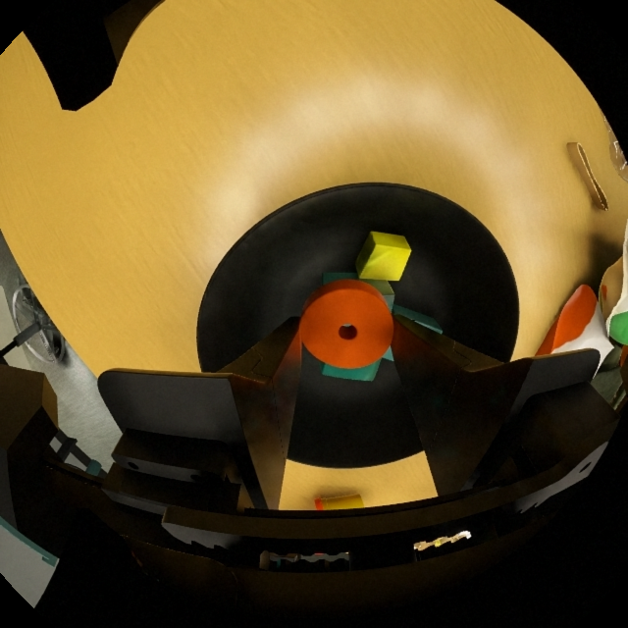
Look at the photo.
The rubber band near (x=578, y=151) sits 123 millimeters from the camera.
Taking depth into account, the point at (x=443, y=163) and the yellow block near (x=387, y=256) are 78 millimeters apart.
The photo places the point at (x=568, y=345) at a depth of 178 millimeters.
Measured from the camera, the orange disc near (x=361, y=302) is 102 millimeters away.
As for the yellow block near (x=387, y=256) and the point at (x=338, y=440), the farther away is the point at (x=338, y=440).
Along the camera's viewing axis, the point at (x=545, y=197) is 154 millimeters out.
The distance from the orange disc near (x=361, y=302) to the rubber band near (x=578, y=151) is 229 millimeters.
In camera coordinates, the point at (x=138, y=133) has a depth of 134 millimeters.
